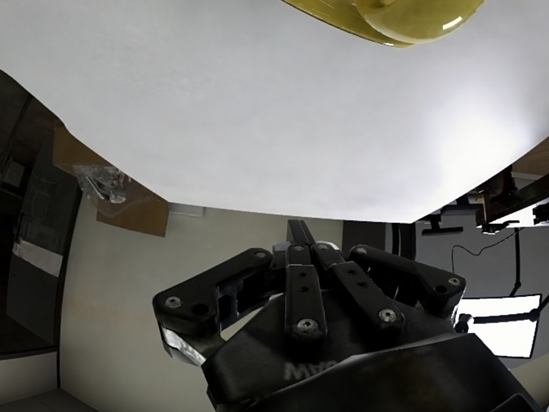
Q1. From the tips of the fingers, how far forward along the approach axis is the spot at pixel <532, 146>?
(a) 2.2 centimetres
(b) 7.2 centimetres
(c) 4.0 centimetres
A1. (b)

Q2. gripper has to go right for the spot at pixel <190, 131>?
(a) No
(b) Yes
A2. (a)

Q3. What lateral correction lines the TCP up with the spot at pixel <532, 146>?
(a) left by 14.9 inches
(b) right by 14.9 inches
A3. (b)

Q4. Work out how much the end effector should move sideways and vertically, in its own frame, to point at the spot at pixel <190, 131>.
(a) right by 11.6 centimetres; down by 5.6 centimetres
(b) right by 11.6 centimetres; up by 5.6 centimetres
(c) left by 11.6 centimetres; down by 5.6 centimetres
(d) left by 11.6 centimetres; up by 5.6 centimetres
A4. (d)

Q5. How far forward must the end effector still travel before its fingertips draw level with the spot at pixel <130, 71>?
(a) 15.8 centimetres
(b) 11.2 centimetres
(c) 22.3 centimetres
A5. (b)

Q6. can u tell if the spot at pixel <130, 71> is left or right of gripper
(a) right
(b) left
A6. (b)

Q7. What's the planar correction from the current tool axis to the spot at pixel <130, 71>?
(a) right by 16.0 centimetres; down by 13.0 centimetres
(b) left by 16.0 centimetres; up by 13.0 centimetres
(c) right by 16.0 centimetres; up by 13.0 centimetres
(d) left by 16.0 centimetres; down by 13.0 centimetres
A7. (b)

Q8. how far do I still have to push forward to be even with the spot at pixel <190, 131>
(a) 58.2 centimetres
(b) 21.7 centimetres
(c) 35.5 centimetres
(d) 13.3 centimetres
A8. (b)

